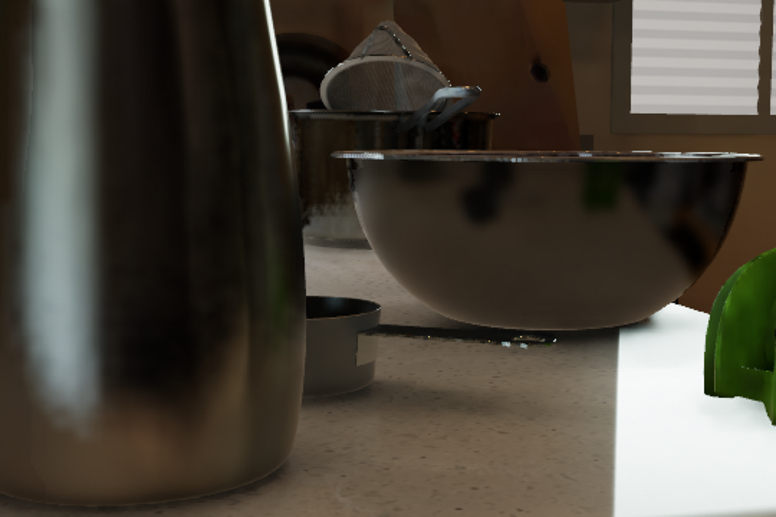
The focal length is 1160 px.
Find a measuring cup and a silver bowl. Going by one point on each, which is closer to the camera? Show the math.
Measuring cup: at (347, 369), depth ≈ 38.0 cm
Silver bowl: at (591, 259), depth ≈ 46.8 cm
Depths: 38.0 < 46.8
Closer: measuring cup
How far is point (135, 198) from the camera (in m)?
0.25
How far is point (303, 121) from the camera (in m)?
0.90
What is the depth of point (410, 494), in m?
0.28
